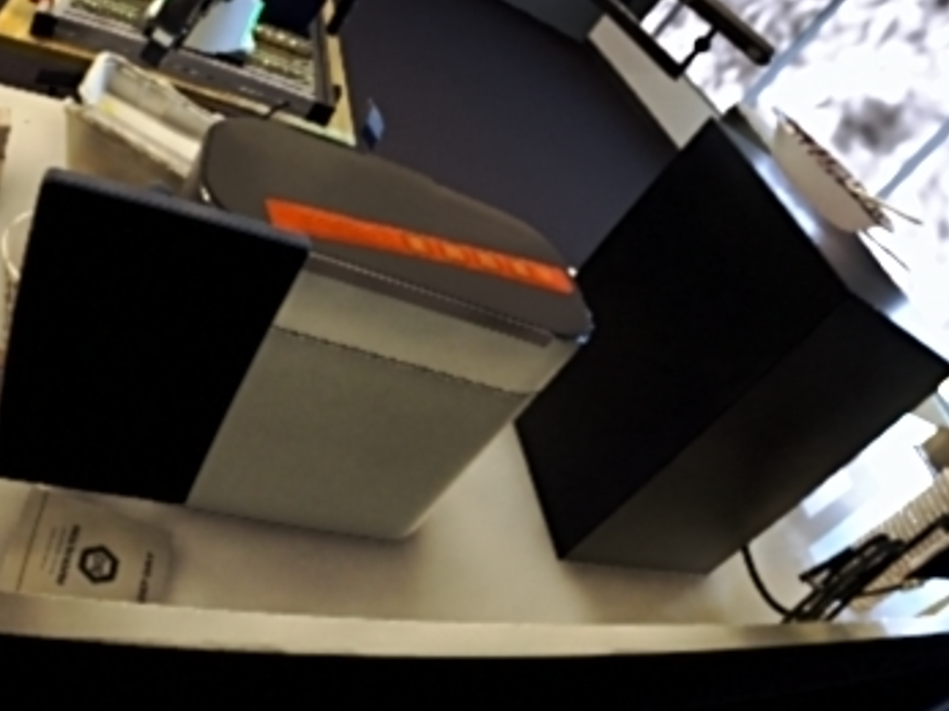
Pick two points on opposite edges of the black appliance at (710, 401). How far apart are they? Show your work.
Physical size ≈ 29.5 cm
Opposite edges: (590, 252), (795, 505)
Size in pixels = √((795 − 590)² + (505 − 252)²) = 326 px
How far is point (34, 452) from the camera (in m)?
0.194
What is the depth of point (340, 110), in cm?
121.9
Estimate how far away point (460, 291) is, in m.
0.404
